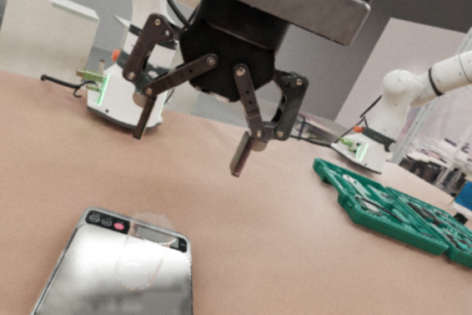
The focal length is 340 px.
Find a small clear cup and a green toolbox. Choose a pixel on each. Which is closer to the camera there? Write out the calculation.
Small clear cup: at (138, 252), depth ≈ 31.9 cm
Green toolbox: at (450, 230), depth ≈ 97.5 cm
Compare the depths: 31.9 < 97.5
Closer: small clear cup
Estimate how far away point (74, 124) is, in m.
0.699
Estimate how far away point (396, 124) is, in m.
1.299
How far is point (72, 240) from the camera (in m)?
0.364
